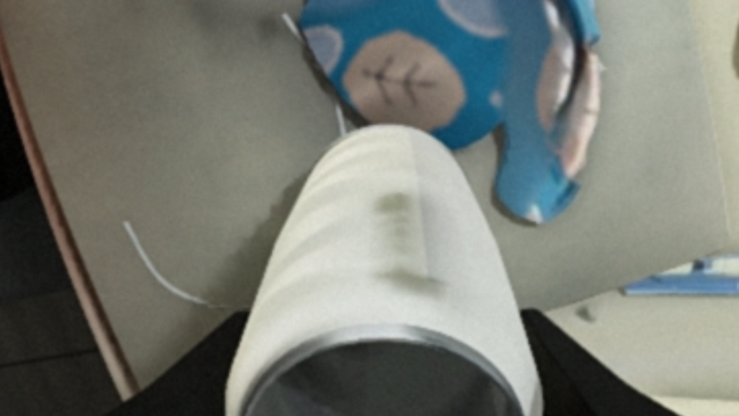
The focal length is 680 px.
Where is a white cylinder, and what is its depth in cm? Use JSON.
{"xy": [402, 376], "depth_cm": 14.5}
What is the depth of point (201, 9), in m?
0.229
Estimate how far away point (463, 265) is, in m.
0.099
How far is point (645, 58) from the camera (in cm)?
23.4
